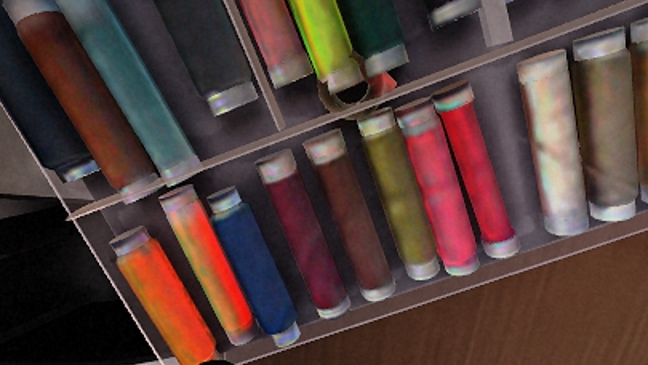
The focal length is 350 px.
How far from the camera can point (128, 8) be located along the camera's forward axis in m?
0.109

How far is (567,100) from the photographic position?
112 millimetres

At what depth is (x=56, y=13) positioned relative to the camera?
0.101m

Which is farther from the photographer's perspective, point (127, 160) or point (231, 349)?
point (231, 349)

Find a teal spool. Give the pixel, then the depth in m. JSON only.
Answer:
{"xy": [160, 130], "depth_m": 0.108}

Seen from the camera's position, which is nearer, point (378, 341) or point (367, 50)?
point (367, 50)

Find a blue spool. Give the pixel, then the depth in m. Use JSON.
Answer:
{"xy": [258, 282], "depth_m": 0.119}

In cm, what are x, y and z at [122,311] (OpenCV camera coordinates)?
(-41.3, 26.5, 69.2)

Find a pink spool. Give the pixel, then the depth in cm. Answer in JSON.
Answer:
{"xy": [429, 173], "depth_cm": 11.5}

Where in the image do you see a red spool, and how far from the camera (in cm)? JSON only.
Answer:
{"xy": [485, 210], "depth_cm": 12.2}

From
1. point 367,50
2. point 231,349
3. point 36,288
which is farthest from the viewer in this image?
point 36,288

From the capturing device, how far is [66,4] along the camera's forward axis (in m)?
0.098

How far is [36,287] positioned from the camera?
57.3 centimetres

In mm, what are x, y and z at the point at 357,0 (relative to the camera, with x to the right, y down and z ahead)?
(9, -50, 100)

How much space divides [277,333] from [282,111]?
0.263 ft

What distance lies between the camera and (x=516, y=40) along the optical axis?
0.118 metres

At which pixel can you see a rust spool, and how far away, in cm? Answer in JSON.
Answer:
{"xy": [116, 154], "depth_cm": 10.7}

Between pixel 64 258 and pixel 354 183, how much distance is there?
68.7 centimetres

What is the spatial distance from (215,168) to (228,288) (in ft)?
0.142

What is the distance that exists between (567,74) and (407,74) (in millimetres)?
48

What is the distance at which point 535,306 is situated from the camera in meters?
0.180

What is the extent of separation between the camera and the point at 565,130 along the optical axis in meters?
0.114

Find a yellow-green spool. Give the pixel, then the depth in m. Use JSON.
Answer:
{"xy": [308, 13], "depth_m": 0.102}
